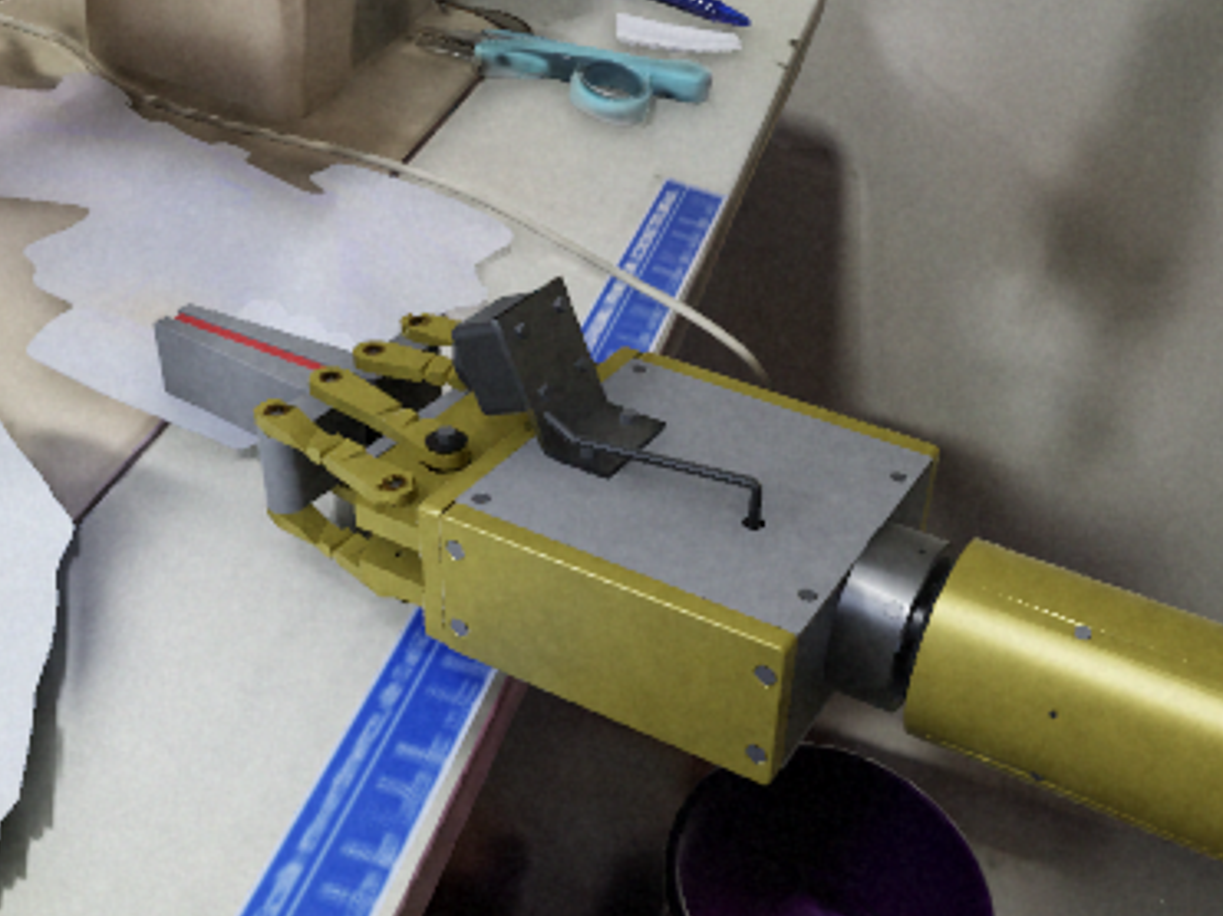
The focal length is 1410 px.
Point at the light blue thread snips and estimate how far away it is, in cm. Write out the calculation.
Position in the image: (674, 74)
Edge pixels: (465, 61), (705, 101)
Size in the image = √((705 − 465)² + (101 − 61)²) = 243 px
Physical size ≈ 10.9 cm
Distance = focal length × physical size ÷ size in the image = 1410 × 10.9 ÷ 243 = 63.2 cm
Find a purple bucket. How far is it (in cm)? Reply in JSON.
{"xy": [792, 848], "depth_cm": 113.2}
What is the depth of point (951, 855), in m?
1.043
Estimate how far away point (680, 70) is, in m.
0.645
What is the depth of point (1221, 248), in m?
1.054
